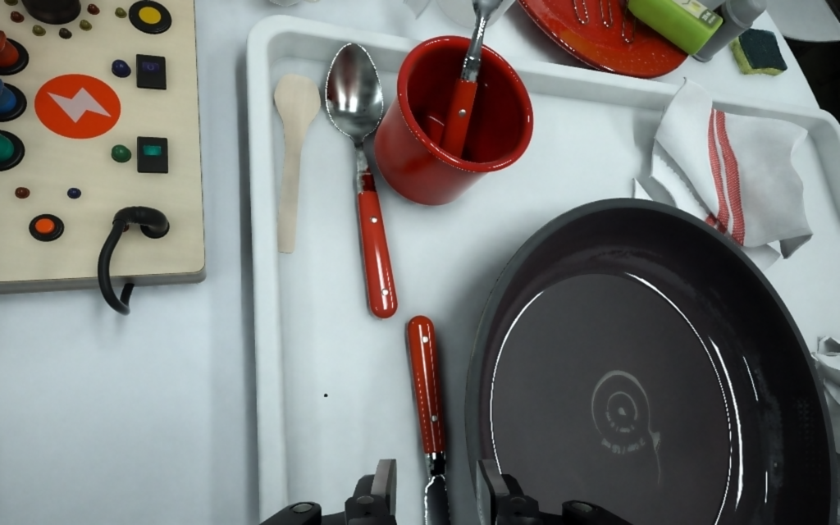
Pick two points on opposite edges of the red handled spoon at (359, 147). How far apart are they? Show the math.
Real size ≈ 19.3 cm
Edges: (348, 44), (378, 317)
Apparent size = √((378 − 348)² + (317 − 44)²) = 275 px
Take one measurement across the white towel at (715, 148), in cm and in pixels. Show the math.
Real size ≈ 14.8 cm
Edges: (662, 109), (806, 217)
Apparent size = √((806 − 662)² + (217 − 109)²) = 180 px
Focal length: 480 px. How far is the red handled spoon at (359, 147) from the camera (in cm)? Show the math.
Depth = focal length × real size ÷ apparent size = 480 × 19.3 ÷ 275 = 33.7 cm
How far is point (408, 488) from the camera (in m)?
0.30
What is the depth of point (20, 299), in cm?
25.8
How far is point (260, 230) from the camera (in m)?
0.28
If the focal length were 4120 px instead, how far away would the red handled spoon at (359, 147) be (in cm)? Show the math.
Depth = focal length × real size ÷ apparent size = 4120 × 19.3 ÷ 275 = 289.1 cm
